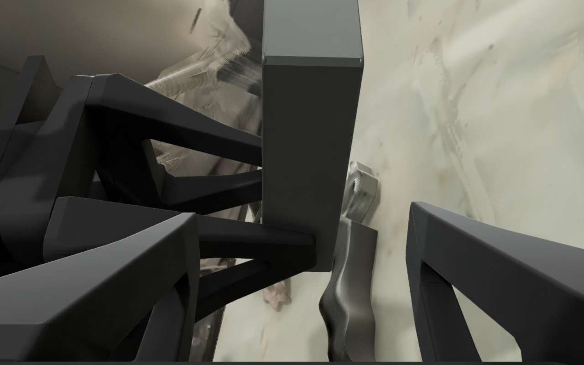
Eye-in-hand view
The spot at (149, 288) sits 9.6cm from the camera.
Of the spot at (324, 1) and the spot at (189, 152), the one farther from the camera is the spot at (189, 152).
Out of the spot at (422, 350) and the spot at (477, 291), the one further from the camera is the spot at (422, 350).
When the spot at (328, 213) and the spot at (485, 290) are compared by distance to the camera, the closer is the spot at (485, 290).
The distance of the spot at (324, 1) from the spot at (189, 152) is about 141.3cm.
